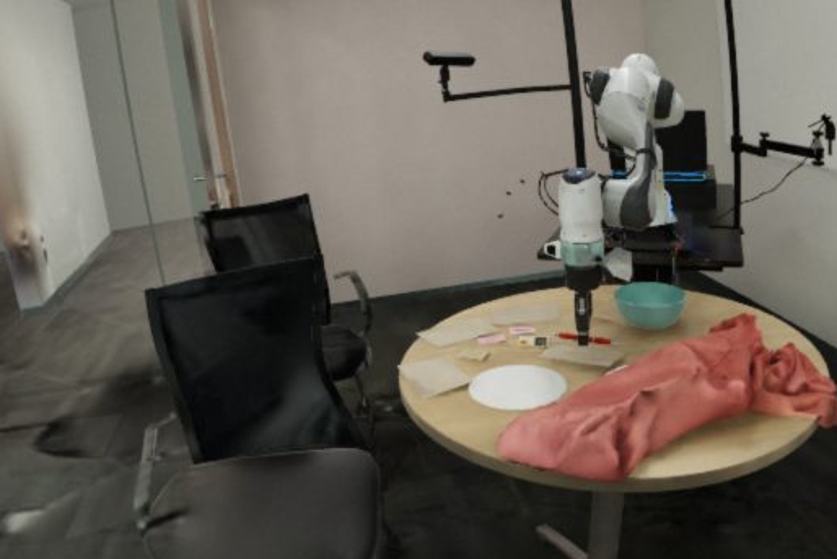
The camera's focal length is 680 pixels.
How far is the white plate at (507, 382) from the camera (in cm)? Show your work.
True size ≈ 18.8 cm
Edge pixels: (469, 387), (566, 387)
Apparent size = 566 - 469 = 97 px
Depth = focal length * true size / apparent size = 680 * 18.8 / 97 = 131.8 cm
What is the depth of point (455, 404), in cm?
123.4
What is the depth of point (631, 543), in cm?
175.1
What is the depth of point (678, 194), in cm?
215.8
